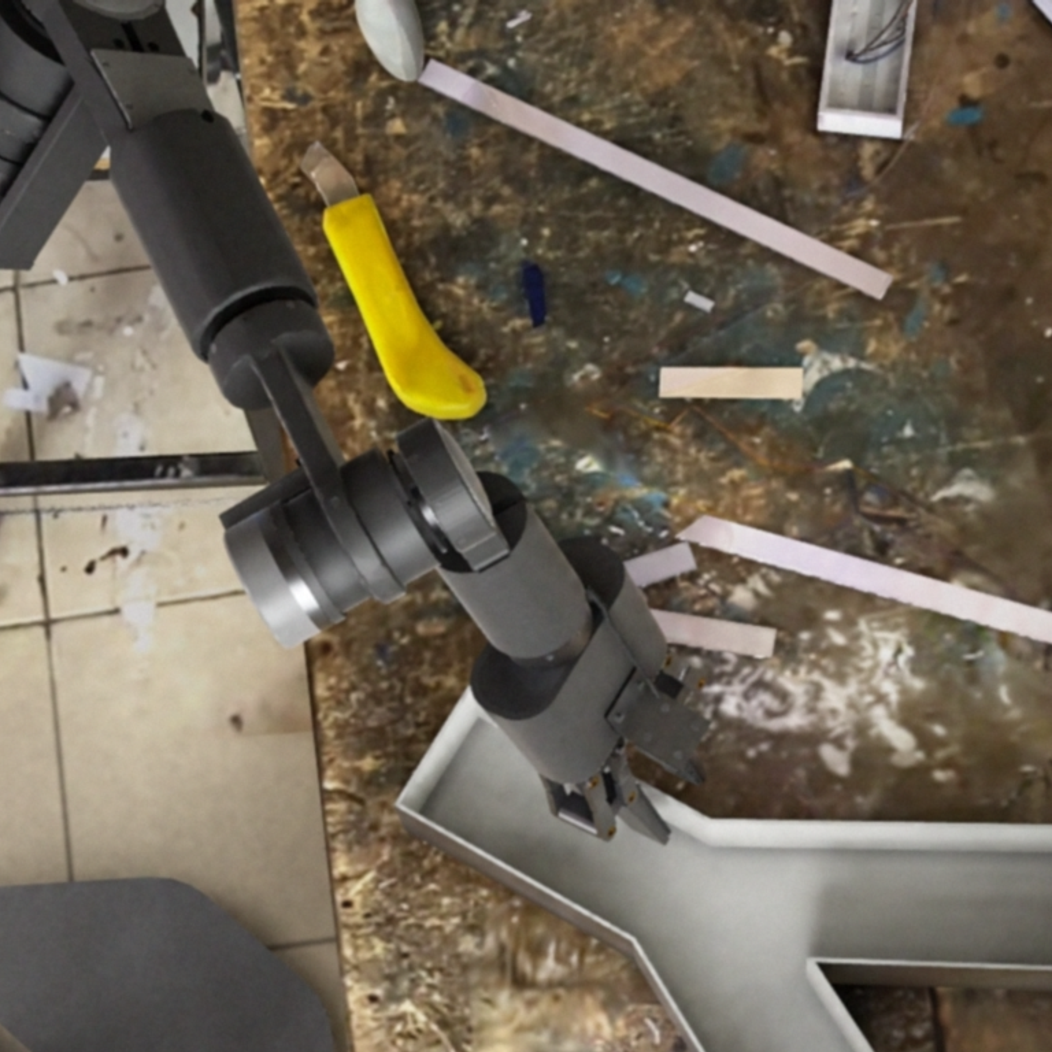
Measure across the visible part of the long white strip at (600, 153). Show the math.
Actual size ≈ 27.7 cm
Endpoints: (424, 71), (887, 288)
Size in the image = sqrt((887 - 424)^2 + (288 - 71)^2) = 511 px
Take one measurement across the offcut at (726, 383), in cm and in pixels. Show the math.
Actual size ≈ 7.3 cm
Endpoints: (660, 383), (802, 383)
Size in the image = 802 - 660 = 142 px
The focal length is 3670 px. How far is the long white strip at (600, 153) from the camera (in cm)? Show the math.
Depth = focal length * actual size / size in the image = 3670 * 27.7 / 511 = 198.9 cm
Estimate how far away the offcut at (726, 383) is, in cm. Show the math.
Depth = focal length * actual size / size in the image = 3670 * 7.3 / 142 = 188.7 cm
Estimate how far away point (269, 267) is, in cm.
155.0
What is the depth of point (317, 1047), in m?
2.793
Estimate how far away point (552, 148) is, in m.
1.959
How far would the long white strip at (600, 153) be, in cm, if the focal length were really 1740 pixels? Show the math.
Depth = focal length * actual size / size in the image = 1740 * 27.7 / 511 = 94.3 cm
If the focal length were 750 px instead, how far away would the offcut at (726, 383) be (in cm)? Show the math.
Depth = focal length * actual size / size in the image = 750 * 7.3 / 142 = 38.6 cm
